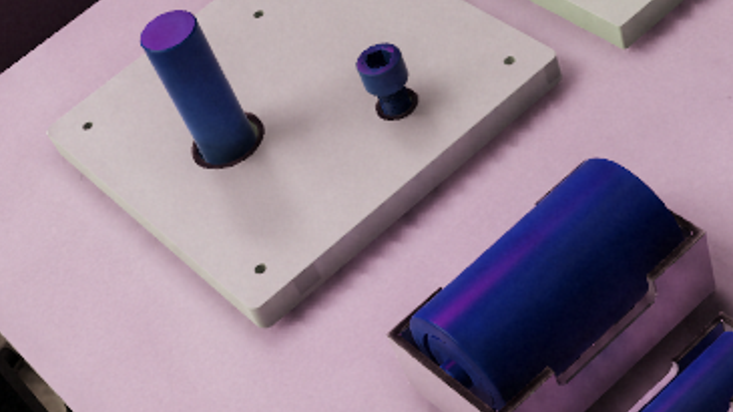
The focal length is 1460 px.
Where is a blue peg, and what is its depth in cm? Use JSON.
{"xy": [195, 59], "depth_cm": 37.9}
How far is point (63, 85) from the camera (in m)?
0.461
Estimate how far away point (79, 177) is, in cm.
43.1
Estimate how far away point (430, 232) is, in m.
0.379
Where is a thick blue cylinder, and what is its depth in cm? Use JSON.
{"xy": [551, 266], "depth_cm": 31.9}
